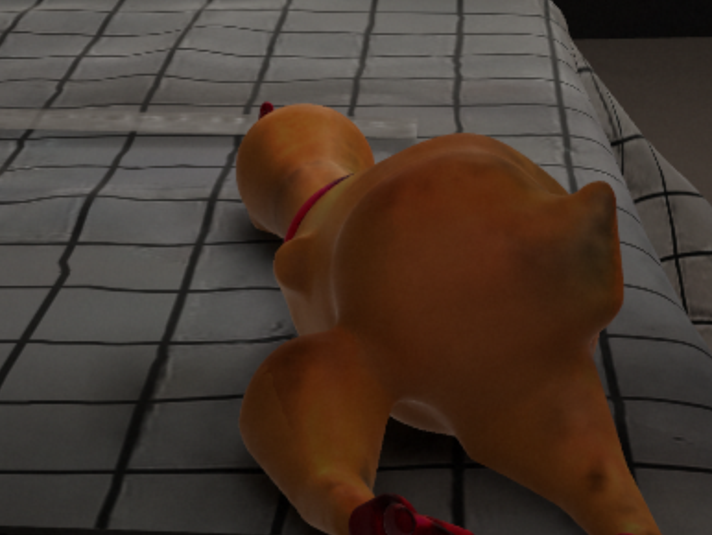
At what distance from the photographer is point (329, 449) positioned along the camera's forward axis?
1.783 ft

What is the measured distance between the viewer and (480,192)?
56.2 cm

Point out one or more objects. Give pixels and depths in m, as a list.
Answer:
- clear ruler (196, 122): 0.905 m
- orange rubber chicken (425, 268): 0.556 m

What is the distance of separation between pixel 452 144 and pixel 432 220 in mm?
39

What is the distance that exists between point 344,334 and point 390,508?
3.36 inches

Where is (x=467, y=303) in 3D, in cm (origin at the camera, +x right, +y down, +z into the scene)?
(2.4, 0.8, 55.5)

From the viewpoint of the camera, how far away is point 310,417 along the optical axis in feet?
1.80

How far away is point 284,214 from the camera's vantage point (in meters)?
0.73

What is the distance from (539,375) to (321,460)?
0.06 m

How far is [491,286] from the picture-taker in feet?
1.82

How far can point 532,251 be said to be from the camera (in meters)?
0.56

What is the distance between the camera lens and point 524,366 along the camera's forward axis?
564 millimetres

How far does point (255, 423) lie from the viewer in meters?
0.56

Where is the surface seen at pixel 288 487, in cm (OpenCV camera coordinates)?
(-1.4, 4.7, 54.7)

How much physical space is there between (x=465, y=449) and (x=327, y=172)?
0.528 ft
